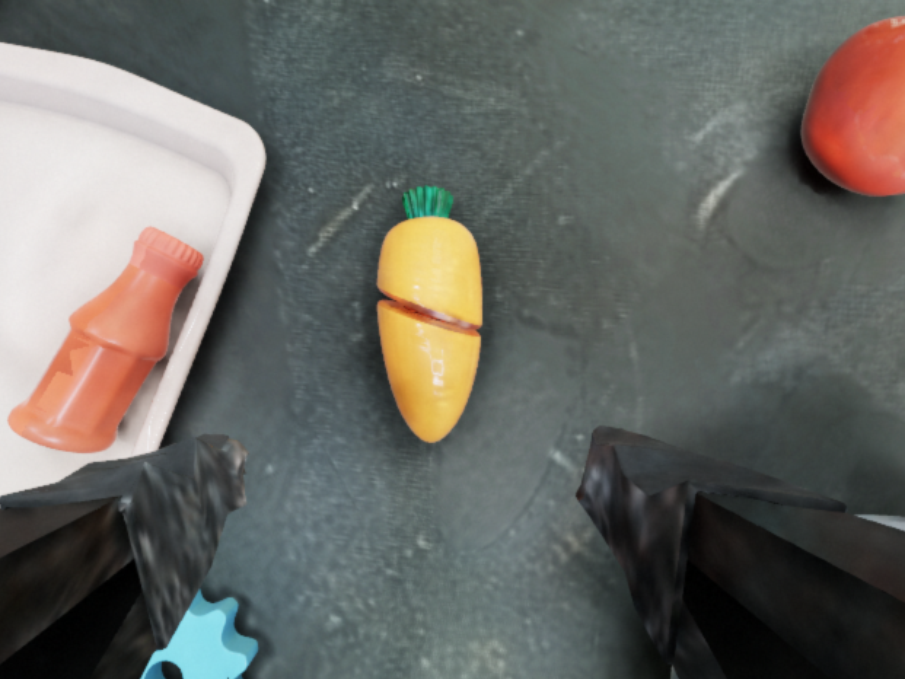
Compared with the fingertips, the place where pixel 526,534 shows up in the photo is lower.
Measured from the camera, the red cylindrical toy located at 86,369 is 13 centimeters away.
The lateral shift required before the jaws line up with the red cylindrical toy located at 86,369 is 10 centimeters left.
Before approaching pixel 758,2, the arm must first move 14 centimeters right and 14 centimeters up.
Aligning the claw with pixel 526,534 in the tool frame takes 4 centimeters right and 6 centimeters down.
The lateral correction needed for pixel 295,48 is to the left.
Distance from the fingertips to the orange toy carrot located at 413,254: 7 centimeters.
